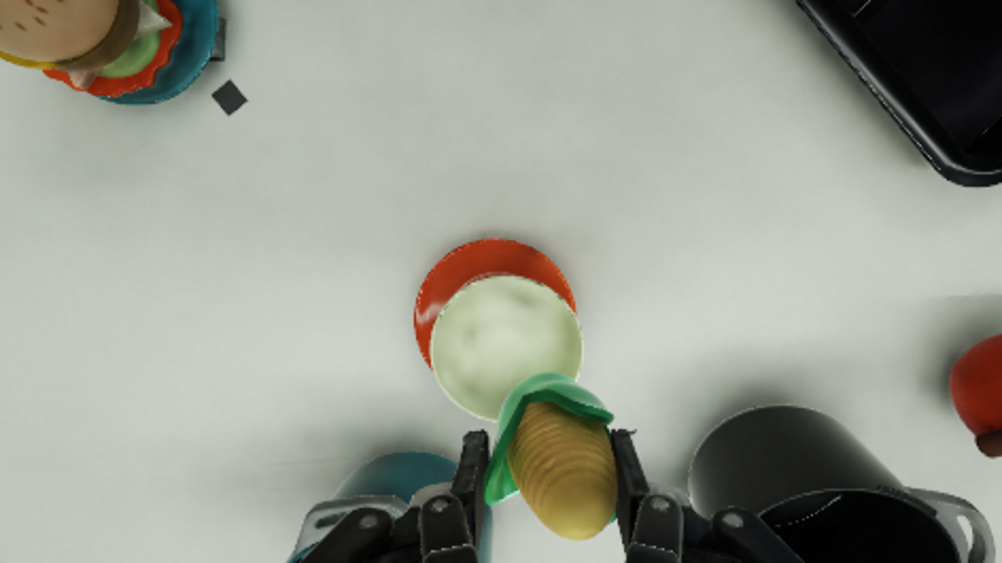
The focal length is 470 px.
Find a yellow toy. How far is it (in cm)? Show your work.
Pixel: (561, 464)
Opposite edges: (543, 523), (577, 382)
Size in pixels = √((577 − 543)² + (523 − 382)²) = 145 px
Actual size ≈ 4.9 cm
Distance = focal length × actual size ÷ size in pixels = 470 × 4.9 ÷ 145 = 15.9 cm
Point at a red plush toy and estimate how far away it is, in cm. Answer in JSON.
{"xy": [1000, 385], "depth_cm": 25.0}
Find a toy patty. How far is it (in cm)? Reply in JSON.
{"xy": [124, 30], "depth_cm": 22.3}
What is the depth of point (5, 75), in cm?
26.1
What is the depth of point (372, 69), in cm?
26.5
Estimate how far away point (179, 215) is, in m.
0.276
